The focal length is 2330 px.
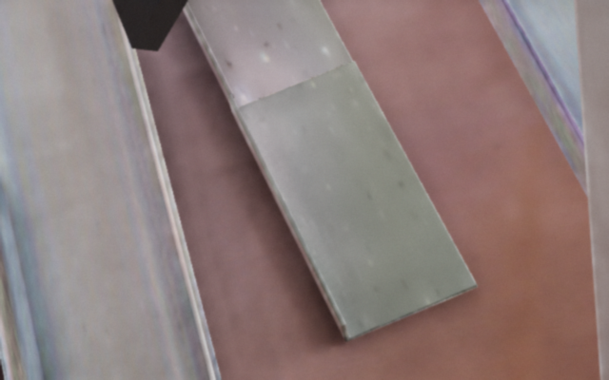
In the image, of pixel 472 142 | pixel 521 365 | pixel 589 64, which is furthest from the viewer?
pixel 472 142

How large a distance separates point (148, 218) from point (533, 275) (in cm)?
9.6

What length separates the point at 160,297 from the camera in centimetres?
55.9

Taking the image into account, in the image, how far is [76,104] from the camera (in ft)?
1.957

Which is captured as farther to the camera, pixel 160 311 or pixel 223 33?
pixel 223 33

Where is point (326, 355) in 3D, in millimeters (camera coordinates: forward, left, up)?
(545, -5, -39)

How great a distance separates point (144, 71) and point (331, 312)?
0.306 ft

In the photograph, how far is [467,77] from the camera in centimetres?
58.7

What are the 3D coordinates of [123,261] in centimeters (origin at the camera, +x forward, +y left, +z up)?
(56.6, 4.4, -1.7)

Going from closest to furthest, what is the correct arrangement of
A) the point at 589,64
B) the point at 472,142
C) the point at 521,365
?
the point at 589,64 → the point at 521,365 → the point at 472,142

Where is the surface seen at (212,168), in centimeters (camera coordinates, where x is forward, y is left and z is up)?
(58.1, 2.3, 0.5)

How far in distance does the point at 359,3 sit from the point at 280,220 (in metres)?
0.070

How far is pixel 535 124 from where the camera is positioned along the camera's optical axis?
0.575 meters

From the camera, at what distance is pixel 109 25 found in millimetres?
611

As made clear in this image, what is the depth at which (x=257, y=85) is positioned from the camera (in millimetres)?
592

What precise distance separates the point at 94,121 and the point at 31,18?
0.041 meters

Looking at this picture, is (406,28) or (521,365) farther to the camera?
(406,28)

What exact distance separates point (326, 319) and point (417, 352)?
0.94 inches

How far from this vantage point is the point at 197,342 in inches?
21.64

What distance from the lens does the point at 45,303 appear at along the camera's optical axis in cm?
56.2

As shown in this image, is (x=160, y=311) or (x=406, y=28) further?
(x=406, y=28)

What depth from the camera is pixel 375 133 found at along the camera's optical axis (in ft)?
1.897

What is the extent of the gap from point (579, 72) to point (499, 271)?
430 millimetres
